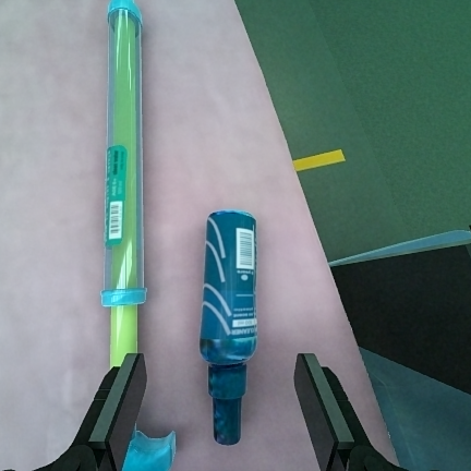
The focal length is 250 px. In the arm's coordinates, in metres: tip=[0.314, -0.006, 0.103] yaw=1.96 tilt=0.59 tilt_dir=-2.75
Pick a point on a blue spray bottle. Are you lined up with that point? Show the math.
Blue spray bottle: pixel (231, 263)
Where the gripper would land: (219, 344)
Offset right in the picture ≈ 0.008 m
Offset up in the picture ≈ 0.052 m
Picture right, in the arm's axes = (cos(yaw), sin(yaw)) = (cos(1.96), sin(1.96)) = (-0.379, 0.925)
Picture up, in the arm's axes = (-sin(yaw), cos(yaw)) = (-0.925, -0.379)
Move = offset right × picture right + offset up × picture up = 0.008 × (-0.379, 0.925) + 0.052 × (-0.925, -0.379) = (-0.051, -0.012) m
New position = tip + move = (0.314, -0.006) + (-0.051, -0.012) = (0.263, -0.018) m
Length of the move = √((-0.051)² + (-0.012)²) = 0.052 m
Lined up (within 0.02 m)? 0.052 ≥ 0.02, so no
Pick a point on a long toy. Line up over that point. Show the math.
Long toy: pixel (124, 139)
Where the gripper would land: (219, 344)
Offset right in the picture ≈ -0.075 m
Offset up in the picture ≈ 0.151 m
Picture right, in the arm's axes = (cos(yaw), sin(yaw)) = (cos(1.96), sin(1.96)) = (-0.379, 0.925)
Picture up, in the arm's axes = (-sin(yaw), cos(yaw)) = (-0.925, -0.379)
Move = offset right × picture right + offset up × picture up = -0.075 × (-0.379, 0.925) + 0.151 × (-0.925, -0.379) = (-0.111, -0.127) m
New position = tip + move = (0.314, -0.006) + (-0.111, -0.127) = (0.203, -0.133) m
Length of the move = √((-0.111)² + (-0.127)²) = 0.169 m
Lined up before moving (within 0.02 m)? 0.169 ≥ 0.02, so no
